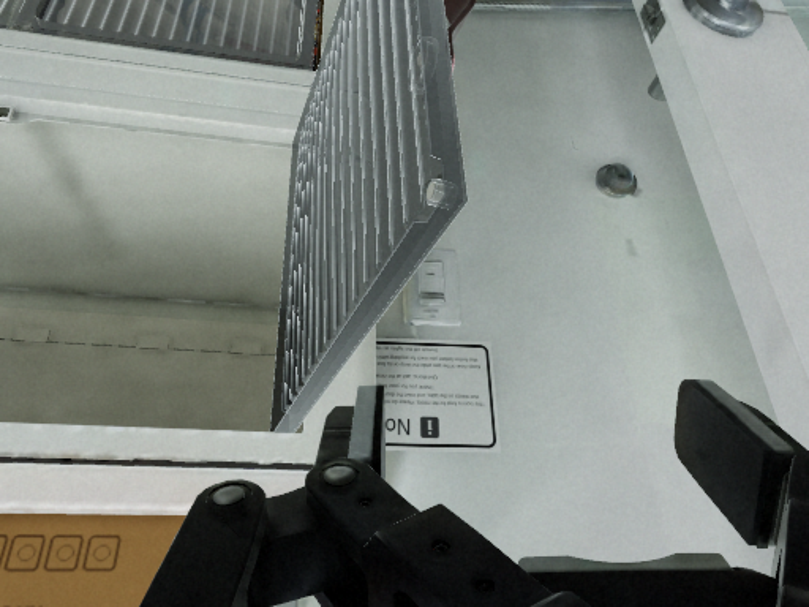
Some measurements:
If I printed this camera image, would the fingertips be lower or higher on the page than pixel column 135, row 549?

higher

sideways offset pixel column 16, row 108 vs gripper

left by 0.262 metres

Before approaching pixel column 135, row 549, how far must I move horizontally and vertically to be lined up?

left by 0.145 metres / down by 0.104 metres

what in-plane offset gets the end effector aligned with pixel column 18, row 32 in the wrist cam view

left by 0.273 metres / up by 0.125 metres

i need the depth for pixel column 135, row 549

approximately 0.265 metres

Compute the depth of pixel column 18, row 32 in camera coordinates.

approximately 0.401 metres

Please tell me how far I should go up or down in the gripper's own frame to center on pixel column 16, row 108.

up by 0.078 metres

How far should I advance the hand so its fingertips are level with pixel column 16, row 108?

approximately 0.256 metres

